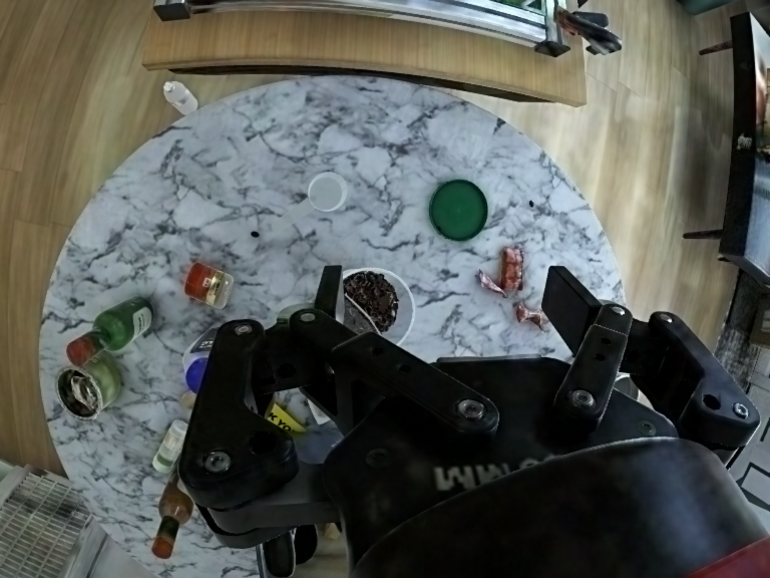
Compute the depth of pixel (387, 322) in camera coordinates.
(A) 702 mm (B) 1106 mm (C) 445 mm
C
After going 400 mm forward, am I still short of the cup at (403, 295)?
(A) Yes (B) No
B
Give the along-axis distance from the fingertip plane to the green sauce bottle at (121, 328).
(A) 167 mm (B) 249 mm
A
